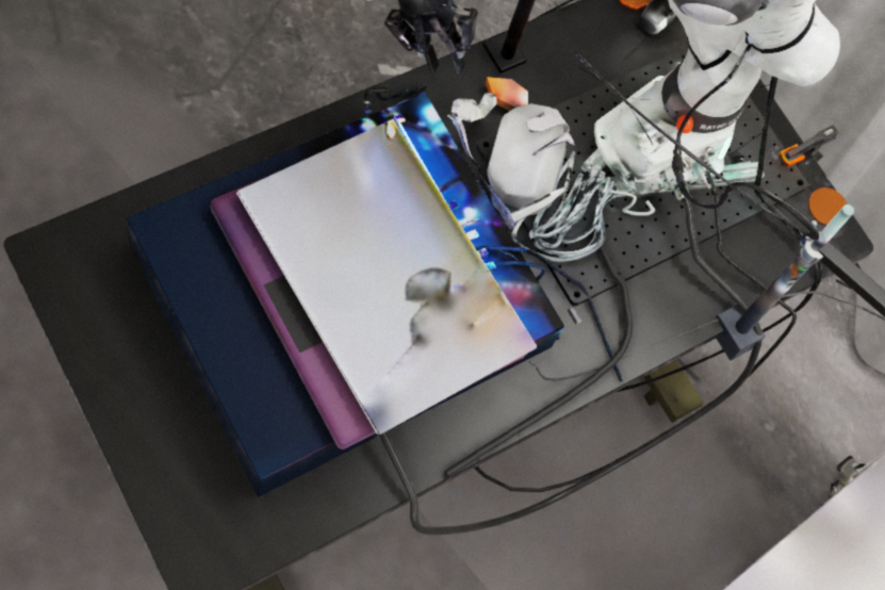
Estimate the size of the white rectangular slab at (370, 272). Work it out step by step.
Real span ≈ 39.8 cm
Edges: (309, 157), (440, 401)
Span in the image = √((440 - 309)² + (401 - 157)²) = 277 px
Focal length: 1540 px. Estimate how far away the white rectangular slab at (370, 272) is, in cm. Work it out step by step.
Distance = focal length × real span / span in the image = 1540 × 39.8 / 277 = 221.3 cm
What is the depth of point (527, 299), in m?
2.213
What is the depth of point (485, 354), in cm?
211.3
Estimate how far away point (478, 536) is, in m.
2.986
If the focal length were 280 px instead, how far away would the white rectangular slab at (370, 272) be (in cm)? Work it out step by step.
Distance = focal length × real span / span in the image = 280 × 39.8 / 277 = 40.2 cm
